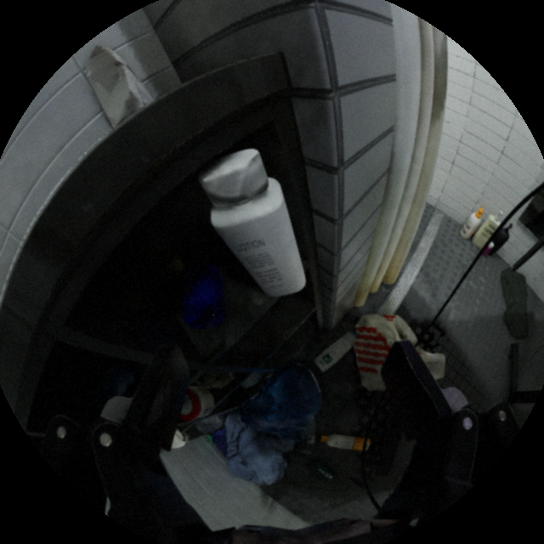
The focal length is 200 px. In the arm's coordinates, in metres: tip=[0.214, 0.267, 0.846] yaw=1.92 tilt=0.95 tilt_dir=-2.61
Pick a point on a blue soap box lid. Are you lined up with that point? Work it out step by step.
Blue soap box lid: at (198, 305)
Going straight down, the gripper lands at: (320, 365)
Offset right in the picture ≈ -0.172 m
Offset up in the picture ≈ 0.082 m
Picture right, in the arm's axes = (cos(yaw), sin(yaw)) = (cos(1.92), sin(1.92)) = (-0.342, 0.940)
Picture up, in the arm's axes = (-sin(yaw), cos(yaw)) = (-0.940, -0.342)
Move = offset right × picture right + offset up × picture up = -0.172 × (-0.342, 0.940) + 0.082 × (-0.940, -0.342) = (-0.018, -0.190) m
Goal = tip + move = (0.214, 0.267) + (-0.018, -0.190) = (0.196, 0.077) m
Length of the move = √((-0.018)² + (-0.190)²) = 0.191 m
Lined up (within 0.02 m)? 0.191 ≥ 0.02, so no
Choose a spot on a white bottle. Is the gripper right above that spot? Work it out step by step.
White bottle: at (232, 179)
Going straight down, the gripper lands at: (320, 365)
Offset right in the picture ≈ -0.035 m
Offset up in the picture ≈ 0.109 m
Picture right, in the arm's axes = (cos(yaw), sin(yaw)) = (cos(1.92), sin(1.92)) = (-0.342, 0.940)
Picture up, in the arm's axes = (-sin(yaw), cos(yaw)) = (-0.940, -0.342)
Move = offset right × picture right + offset up × picture up = -0.035 × (-0.342, 0.940) + 0.109 × (-0.940, -0.342) = (-0.090, -0.070) m
Goal = tip + move = (0.214, 0.267) + (-0.090, -0.070) = (0.124, 0.197) m
Length of the move = √((-0.090)² + (-0.070)²) = 0.114 m
Lined up (within 0.02 m)? 0.114 ≥ 0.02, so no
